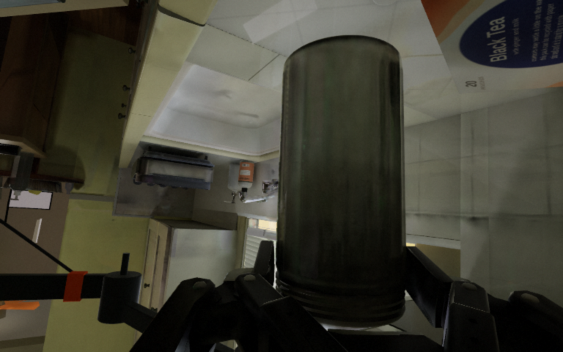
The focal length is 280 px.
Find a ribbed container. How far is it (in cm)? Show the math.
Position in the image: (325, 225)
Opposite edges: (341, 35), (341, 294)
Apparent size = 294 - 35 = 259 px
Real size: about 11.8 cm
Distance = focal length * real size / apparent size = 280 * 11.8 / 259 = 12.8 cm
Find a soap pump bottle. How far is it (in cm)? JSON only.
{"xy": [246, 184], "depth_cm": 131.5}
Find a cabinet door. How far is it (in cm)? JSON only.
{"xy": [150, 255], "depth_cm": 186.8}
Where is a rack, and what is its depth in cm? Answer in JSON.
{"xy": [152, 180], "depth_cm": 115.0}
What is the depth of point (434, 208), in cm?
59.6
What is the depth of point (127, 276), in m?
0.438
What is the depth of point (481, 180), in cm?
52.6
